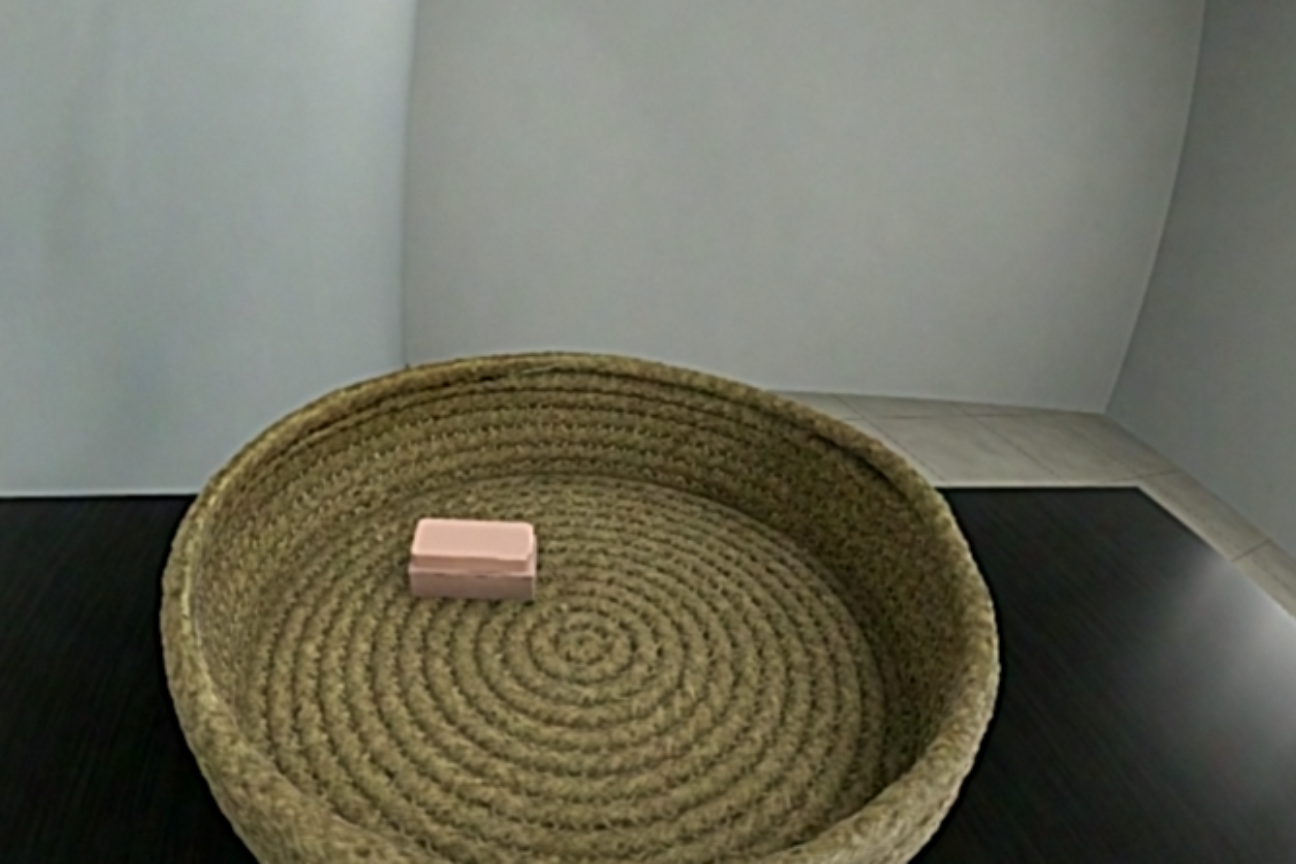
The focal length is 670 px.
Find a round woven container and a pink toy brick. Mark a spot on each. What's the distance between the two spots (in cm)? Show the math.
Round woven container: pixel (694, 731), depth ≈ 16.3 cm
Pink toy brick: pixel (454, 572), depth ≈ 18.7 cm
Gap in the image plane ≈ 7.9 cm
Depth gap = 18.7 - 16.3 = 2.4 cm
Distance = sqrt(gap in the image plane^2 + depth gap^2) = sqrt(7.9^2 + 2.4^2) = 8.3 cm
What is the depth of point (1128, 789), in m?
0.157
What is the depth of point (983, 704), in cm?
11.8
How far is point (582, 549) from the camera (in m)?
0.224
